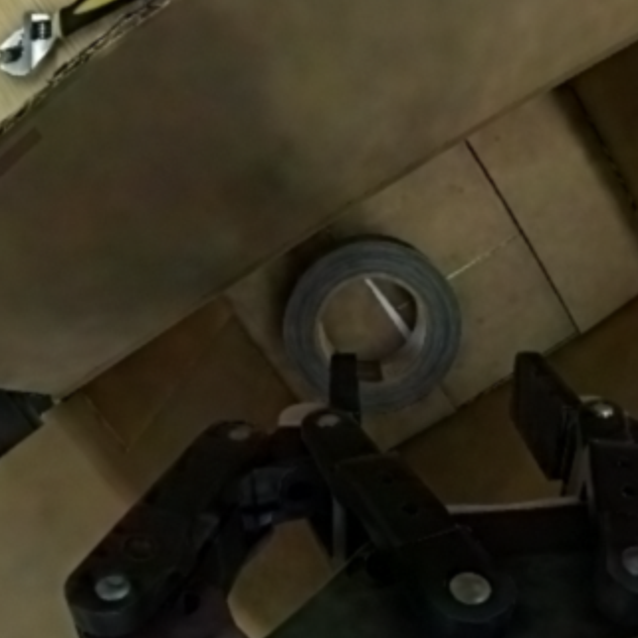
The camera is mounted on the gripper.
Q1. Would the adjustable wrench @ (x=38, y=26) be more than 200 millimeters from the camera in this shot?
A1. Yes

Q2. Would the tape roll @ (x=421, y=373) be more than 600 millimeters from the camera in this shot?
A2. No

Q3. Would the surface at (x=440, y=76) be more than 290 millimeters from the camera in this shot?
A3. No

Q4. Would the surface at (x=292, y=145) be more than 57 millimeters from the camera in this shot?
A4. Yes

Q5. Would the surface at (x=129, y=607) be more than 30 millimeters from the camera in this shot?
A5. Yes

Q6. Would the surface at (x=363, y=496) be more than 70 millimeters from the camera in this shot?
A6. Yes

